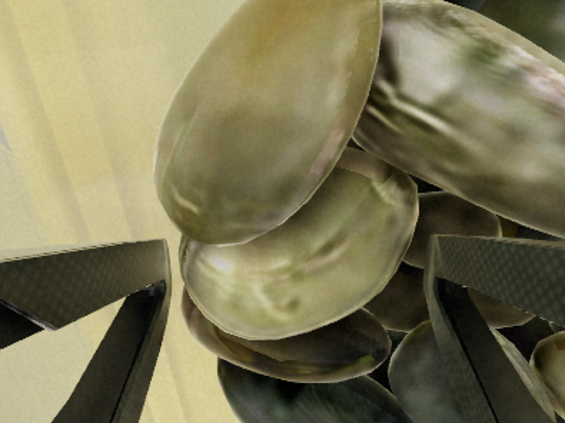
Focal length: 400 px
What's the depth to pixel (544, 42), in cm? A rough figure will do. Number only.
9
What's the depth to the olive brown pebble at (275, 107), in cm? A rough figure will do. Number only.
7
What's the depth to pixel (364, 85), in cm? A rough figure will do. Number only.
7
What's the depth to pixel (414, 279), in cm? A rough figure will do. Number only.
12
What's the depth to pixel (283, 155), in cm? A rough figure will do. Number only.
7
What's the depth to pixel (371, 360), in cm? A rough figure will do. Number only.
10
